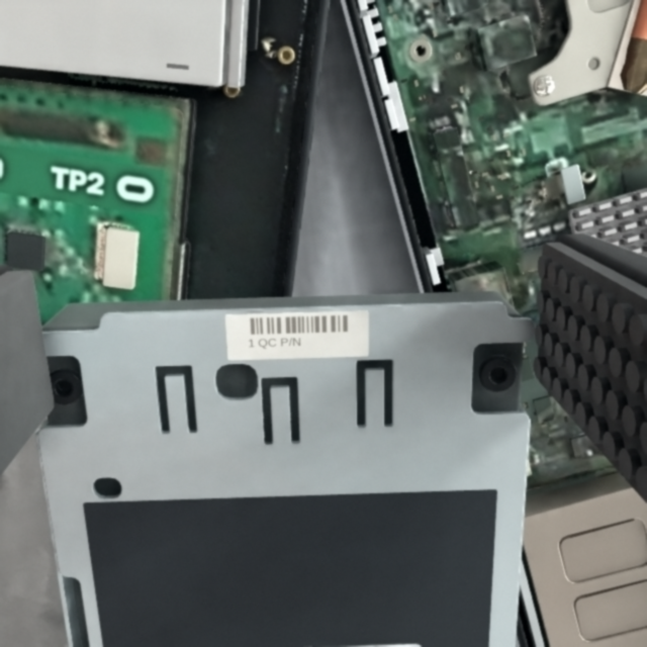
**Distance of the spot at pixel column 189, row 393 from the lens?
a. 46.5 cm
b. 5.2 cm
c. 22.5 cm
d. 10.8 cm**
d.

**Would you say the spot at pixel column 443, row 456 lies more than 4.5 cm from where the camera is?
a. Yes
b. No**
a.

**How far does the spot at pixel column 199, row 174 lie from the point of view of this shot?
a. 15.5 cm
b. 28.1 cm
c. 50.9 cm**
a.

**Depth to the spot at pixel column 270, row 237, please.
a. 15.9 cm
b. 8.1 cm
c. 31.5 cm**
a.

